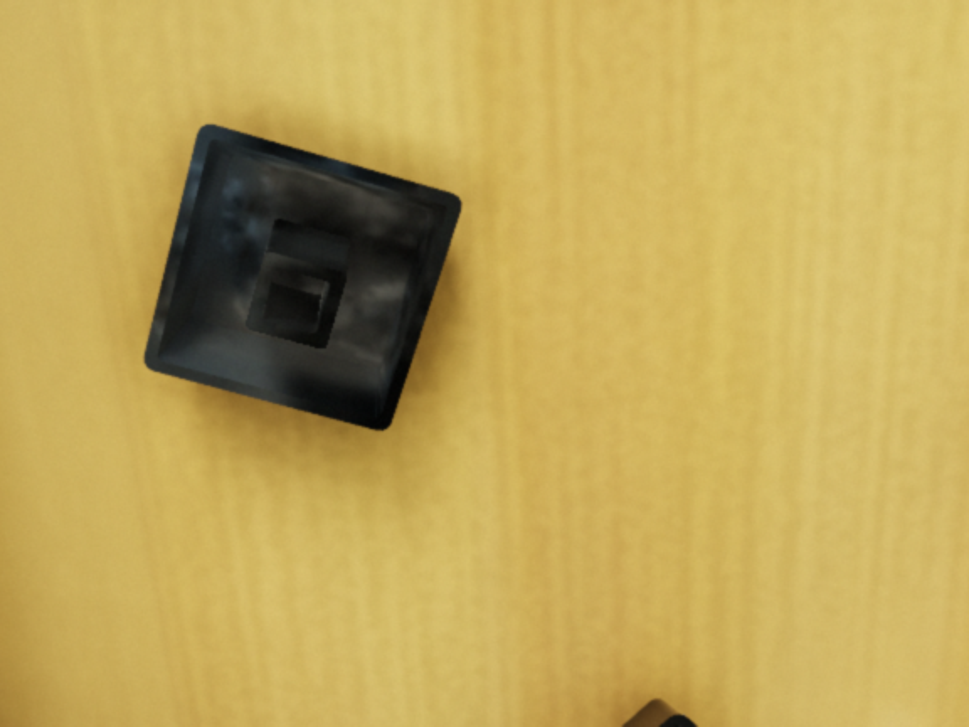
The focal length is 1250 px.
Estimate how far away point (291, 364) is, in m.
0.091
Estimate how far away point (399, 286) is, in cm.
9.0
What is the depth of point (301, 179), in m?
0.087
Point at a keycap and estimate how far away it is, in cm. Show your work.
Location: (266, 303)
Opposite edges: (170, 244), (425, 316)
Apparent size = √((425 - 170)² + (316 - 244)²) = 265 px
True size ≈ 1.8 cm
Distance = focal length · true size / apparent size = 1250 · 1.8 / 265 = 8.5 cm
